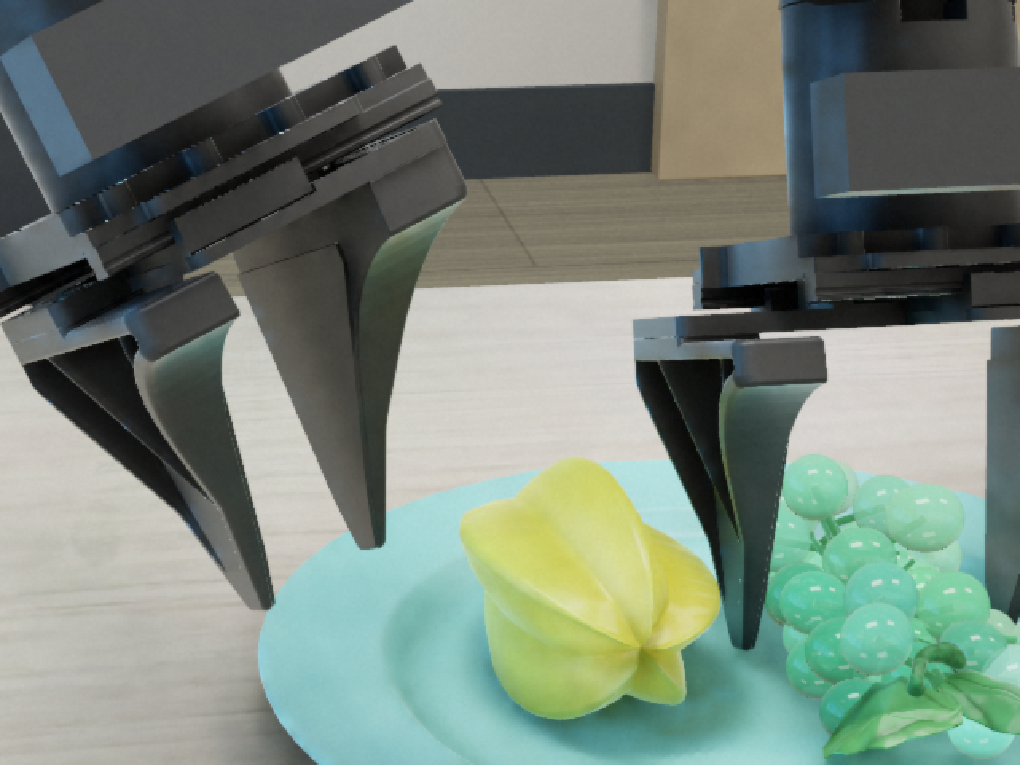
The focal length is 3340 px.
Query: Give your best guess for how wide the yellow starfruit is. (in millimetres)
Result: 57 mm
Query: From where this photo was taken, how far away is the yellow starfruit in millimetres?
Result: 782 mm
